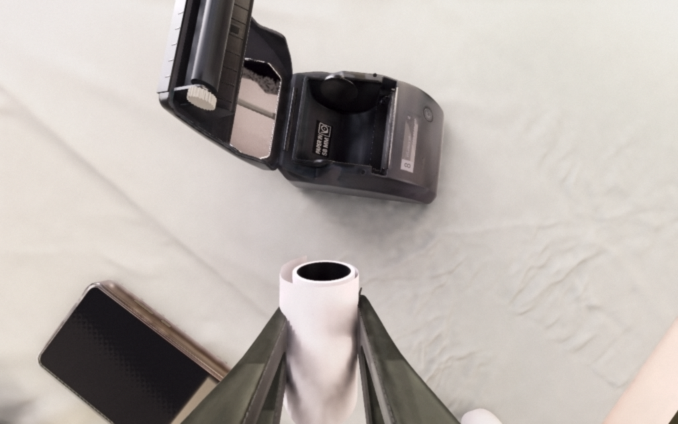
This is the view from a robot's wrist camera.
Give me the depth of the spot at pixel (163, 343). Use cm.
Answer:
Estimated at 16.7 cm.
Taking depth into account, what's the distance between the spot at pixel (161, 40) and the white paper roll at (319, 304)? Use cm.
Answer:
roughly 29.7 cm
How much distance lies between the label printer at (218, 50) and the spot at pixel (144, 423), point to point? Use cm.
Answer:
Roughly 26.7 cm.
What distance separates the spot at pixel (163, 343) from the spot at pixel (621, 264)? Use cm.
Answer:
About 39.3 cm, straight-line.
